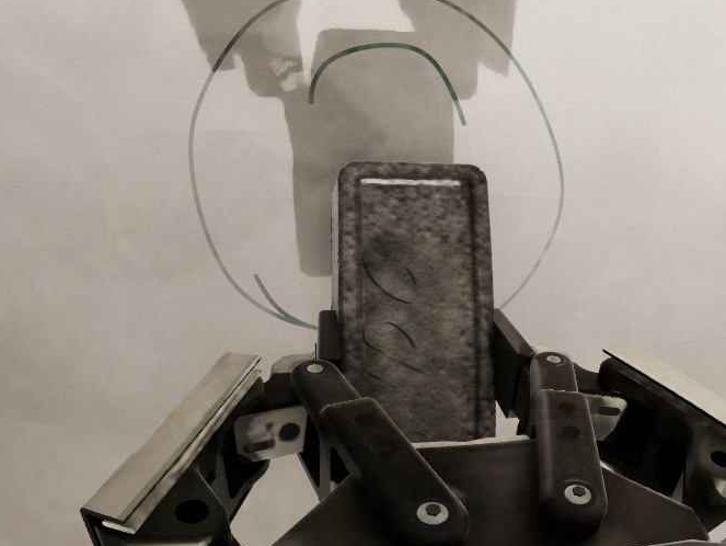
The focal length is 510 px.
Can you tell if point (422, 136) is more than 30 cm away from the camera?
No.
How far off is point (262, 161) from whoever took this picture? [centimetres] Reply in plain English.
Maybe 20.2 cm.
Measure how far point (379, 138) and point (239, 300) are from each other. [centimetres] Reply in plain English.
approx 9.2 cm
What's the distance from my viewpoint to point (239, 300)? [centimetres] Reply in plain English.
Roughly 21.8 cm.
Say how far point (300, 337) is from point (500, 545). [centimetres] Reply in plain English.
I'd say 16.0 cm.
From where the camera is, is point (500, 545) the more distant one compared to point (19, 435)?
No.
